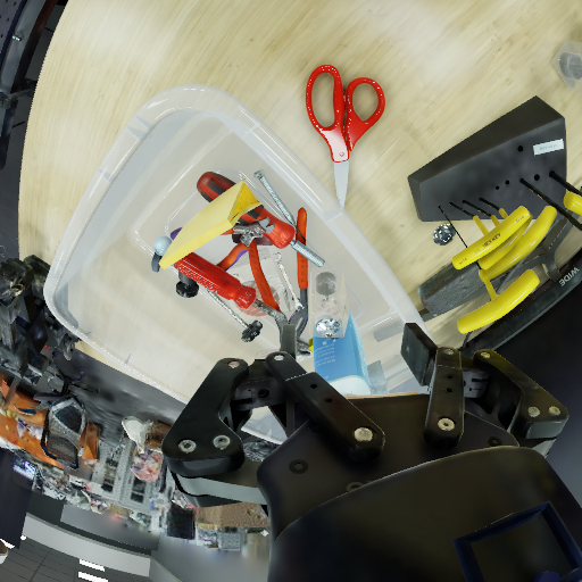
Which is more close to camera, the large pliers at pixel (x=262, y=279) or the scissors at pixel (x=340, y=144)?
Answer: The nearer one is the scissors.
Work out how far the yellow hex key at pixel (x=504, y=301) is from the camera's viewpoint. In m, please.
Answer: I'd say 0.170 m.
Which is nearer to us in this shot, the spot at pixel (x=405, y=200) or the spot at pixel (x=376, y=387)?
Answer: Looks like the spot at pixel (x=405, y=200).
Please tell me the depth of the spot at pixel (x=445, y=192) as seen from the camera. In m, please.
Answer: Estimated at 0.259 m.
